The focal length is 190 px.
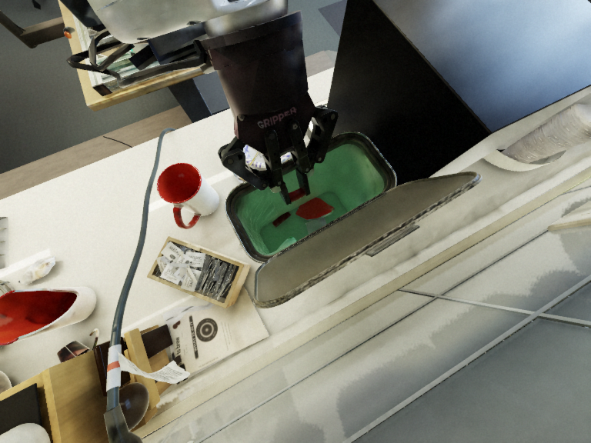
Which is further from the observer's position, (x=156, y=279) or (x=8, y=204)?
(x=8, y=204)

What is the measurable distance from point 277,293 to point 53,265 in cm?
61.2

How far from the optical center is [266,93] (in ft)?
0.47

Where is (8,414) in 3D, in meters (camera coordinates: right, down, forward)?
(-0.327, 0.221, 0.215)

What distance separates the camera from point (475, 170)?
1.686ft

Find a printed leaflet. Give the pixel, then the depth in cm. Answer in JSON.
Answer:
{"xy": [225, 328], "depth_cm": 40.9}

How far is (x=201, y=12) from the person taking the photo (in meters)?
0.08

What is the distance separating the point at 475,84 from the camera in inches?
6.65

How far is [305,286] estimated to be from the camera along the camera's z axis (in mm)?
137

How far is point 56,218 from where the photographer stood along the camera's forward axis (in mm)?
477

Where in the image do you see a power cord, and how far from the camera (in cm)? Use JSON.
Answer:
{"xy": [112, 402], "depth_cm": 18.0}

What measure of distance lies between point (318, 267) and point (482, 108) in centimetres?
19.6

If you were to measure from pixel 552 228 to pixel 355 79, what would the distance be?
0.34m

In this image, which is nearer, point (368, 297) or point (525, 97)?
point (525, 97)

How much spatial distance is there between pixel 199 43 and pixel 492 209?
2.237 feet

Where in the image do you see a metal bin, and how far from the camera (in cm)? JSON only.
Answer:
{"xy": [303, 264], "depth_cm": 17.6}

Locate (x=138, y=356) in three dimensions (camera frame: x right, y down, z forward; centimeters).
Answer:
(-24.9, 21.4, 30.0)

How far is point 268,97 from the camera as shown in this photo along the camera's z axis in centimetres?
14.7

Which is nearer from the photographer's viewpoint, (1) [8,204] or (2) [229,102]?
(2) [229,102]

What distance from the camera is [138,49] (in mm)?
643
